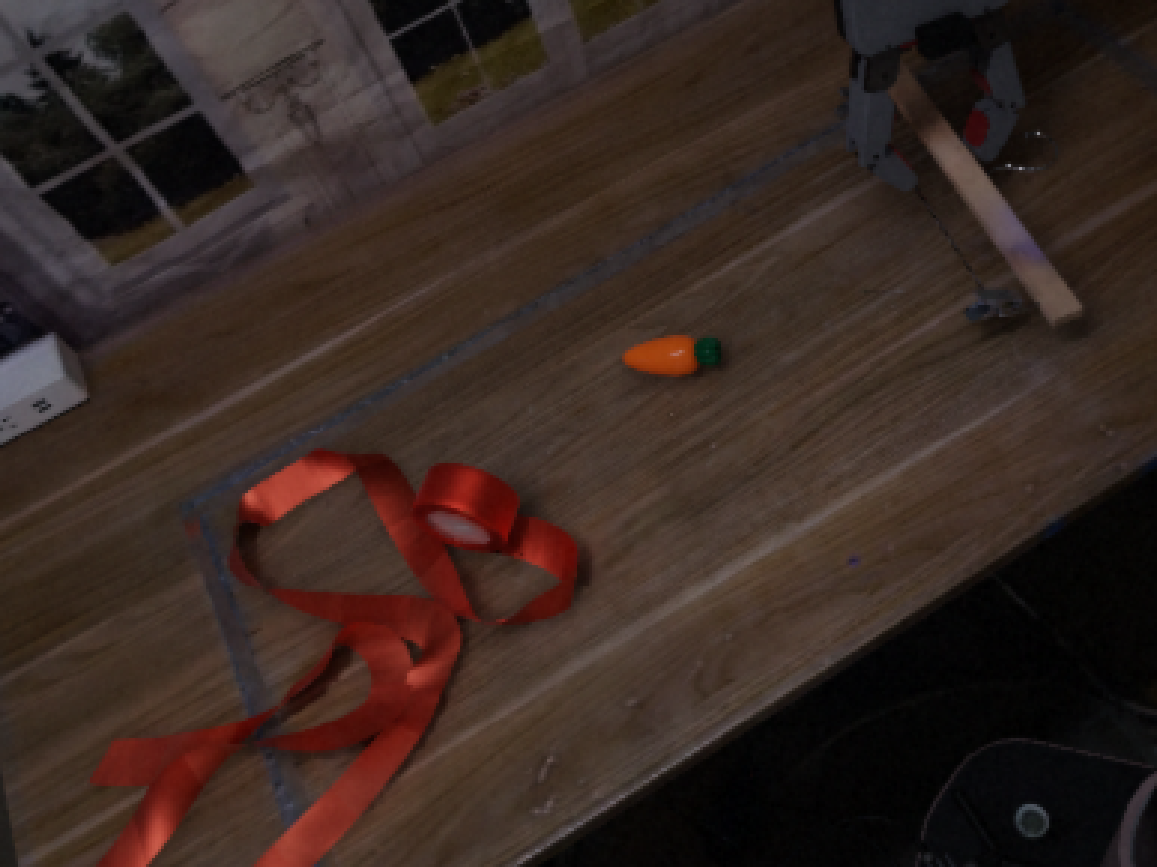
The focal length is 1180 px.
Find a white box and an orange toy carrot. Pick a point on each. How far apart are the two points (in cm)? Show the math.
White box: pixel (25, 396), depth ≈ 118.4 cm
Orange toy carrot: pixel (638, 357), depth ≈ 109.2 cm
Offset in the image plane ≈ 61.8 cm
Depth offset = 118.4 − 109.2 = 9.2 cm
Total distance = √(offset in the image plane² + depth offset²) = √(61.8² + 9.2²) = 62.5 cm
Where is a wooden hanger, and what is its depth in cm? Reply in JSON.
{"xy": [997, 213], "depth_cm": 106.0}
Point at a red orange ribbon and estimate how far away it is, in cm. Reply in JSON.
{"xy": [458, 491], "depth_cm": 97.2}
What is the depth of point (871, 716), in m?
1.76
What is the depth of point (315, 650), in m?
1.01
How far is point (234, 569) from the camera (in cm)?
105.8
